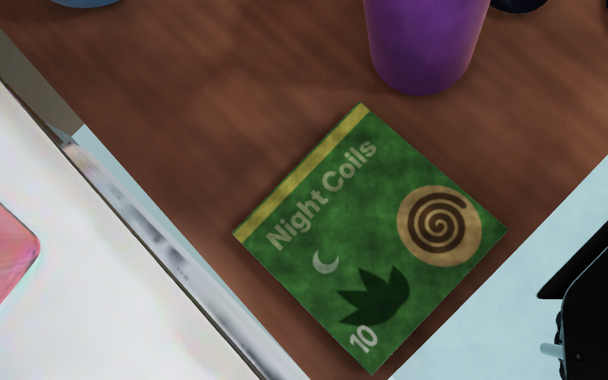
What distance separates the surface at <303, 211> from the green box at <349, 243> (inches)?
~1.6 inches
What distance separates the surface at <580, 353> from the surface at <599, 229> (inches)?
~11.2 inches
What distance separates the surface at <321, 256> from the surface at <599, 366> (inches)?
~22.5 inches
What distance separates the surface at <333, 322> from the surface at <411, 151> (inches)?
~5.2 inches
